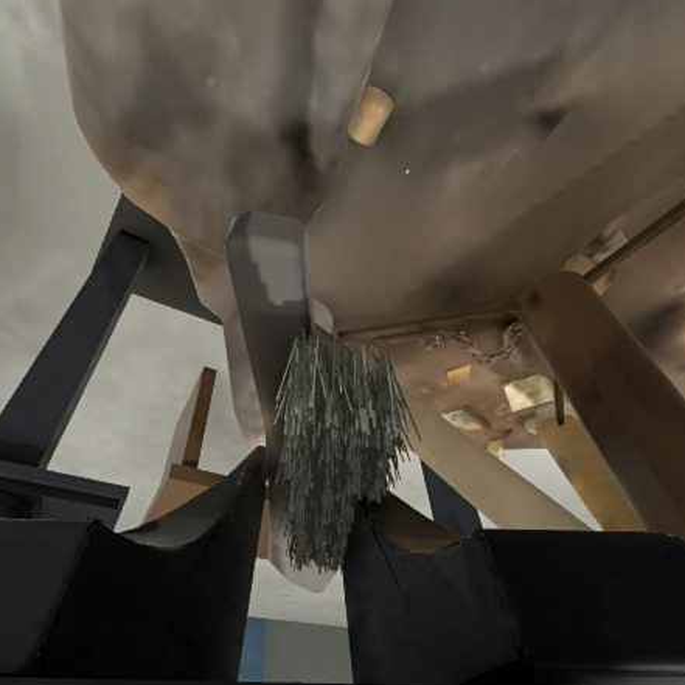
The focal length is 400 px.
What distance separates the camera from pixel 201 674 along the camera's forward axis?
6.4 cm

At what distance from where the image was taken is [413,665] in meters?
0.050

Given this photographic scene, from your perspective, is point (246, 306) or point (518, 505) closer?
point (246, 306)

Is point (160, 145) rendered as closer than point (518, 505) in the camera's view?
No

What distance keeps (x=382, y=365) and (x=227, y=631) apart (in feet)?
0.231

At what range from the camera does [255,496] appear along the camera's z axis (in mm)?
116

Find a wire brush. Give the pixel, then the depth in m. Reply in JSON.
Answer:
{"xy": [350, 446], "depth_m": 0.081}

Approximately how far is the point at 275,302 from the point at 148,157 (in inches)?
5.65

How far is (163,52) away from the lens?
155 mm

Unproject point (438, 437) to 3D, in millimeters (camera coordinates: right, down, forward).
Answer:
(39, 41, 166)

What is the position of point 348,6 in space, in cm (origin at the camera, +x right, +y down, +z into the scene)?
(0.0, -11.2, 15.1)

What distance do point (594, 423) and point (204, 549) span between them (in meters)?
0.170

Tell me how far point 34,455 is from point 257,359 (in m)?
0.409

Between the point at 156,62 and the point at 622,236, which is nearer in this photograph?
the point at 156,62

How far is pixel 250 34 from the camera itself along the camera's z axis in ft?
0.495

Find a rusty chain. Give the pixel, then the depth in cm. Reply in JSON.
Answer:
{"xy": [469, 350], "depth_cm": 27.2}

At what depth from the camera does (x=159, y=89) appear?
16.2cm

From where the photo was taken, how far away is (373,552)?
7.5 centimetres

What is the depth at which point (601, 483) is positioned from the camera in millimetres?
233

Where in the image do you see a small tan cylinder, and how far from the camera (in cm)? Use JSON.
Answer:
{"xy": [376, 103], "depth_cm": 17.2}
